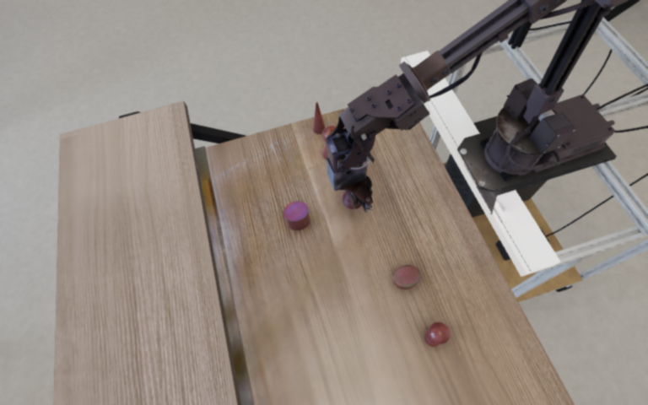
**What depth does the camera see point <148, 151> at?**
Depth: 22.5 inches.

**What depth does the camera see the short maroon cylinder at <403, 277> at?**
Depth: 22.6 inches.

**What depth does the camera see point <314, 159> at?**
Depth: 27.5 inches.

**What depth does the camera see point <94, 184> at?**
Depth: 21.7 inches.

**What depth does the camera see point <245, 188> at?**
Depth: 26.8 inches.

